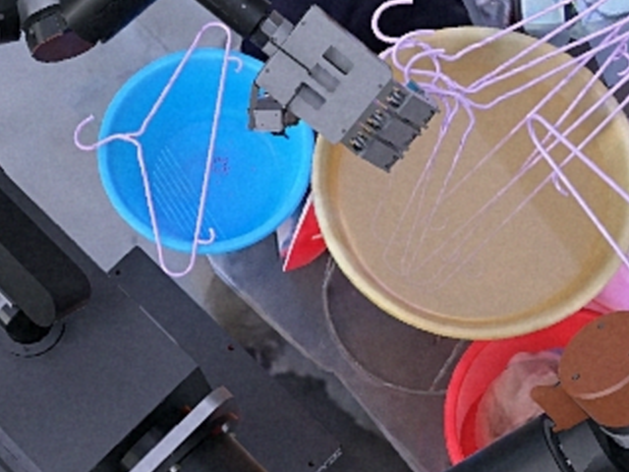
Relative to the camera, pixel (52, 408) sits at a depth of 0.992 metres.
Pixel (504, 388) and pixel (592, 431) sit about 0.875 metres from each other.
Comparing how far pixel (478, 24) and pixel (504, 388) are from the camera, the nearer is pixel (504, 388).
Measured point to point, pixel (227, 459) and pixel (478, 24) are 1.546 metres apart.
The distance from the camera to pixel (592, 431) is 0.667 metres.
